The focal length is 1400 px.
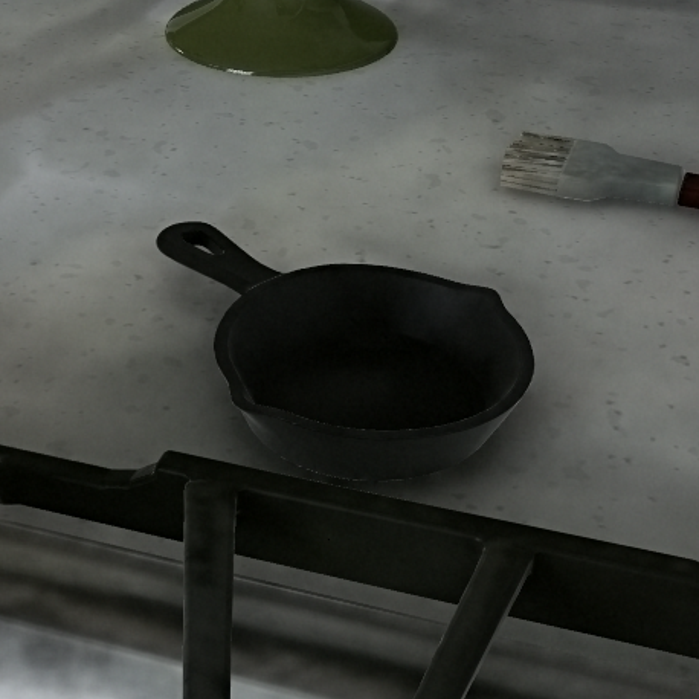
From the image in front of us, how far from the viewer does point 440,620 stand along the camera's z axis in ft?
1.163

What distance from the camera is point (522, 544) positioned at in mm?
313

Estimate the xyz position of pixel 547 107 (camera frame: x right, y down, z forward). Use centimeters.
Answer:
(8.8, -10.8, 62.7)

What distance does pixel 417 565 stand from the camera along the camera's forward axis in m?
0.327

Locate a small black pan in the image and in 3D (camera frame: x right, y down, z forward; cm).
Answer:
[328, 409], at (-0.6, 1.8, 42.3)

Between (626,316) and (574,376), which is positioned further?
(626,316)

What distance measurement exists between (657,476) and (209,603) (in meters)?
0.164

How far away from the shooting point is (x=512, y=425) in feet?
1.395

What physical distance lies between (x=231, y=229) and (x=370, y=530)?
0.221 meters

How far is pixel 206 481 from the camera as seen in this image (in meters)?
0.327

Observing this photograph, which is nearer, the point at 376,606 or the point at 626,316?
the point at 376,606

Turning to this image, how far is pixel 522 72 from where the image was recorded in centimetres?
66.1

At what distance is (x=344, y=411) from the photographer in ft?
1.386

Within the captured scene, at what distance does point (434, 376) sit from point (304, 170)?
6.13 inches

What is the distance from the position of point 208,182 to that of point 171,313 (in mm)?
99

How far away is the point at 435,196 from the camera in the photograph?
0.550 m

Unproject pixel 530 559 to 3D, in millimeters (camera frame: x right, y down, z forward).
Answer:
(39, 46, 310)

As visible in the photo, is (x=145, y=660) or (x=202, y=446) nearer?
(x=145, y=660)

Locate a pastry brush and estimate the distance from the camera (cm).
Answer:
[605,165], 55.6 cm
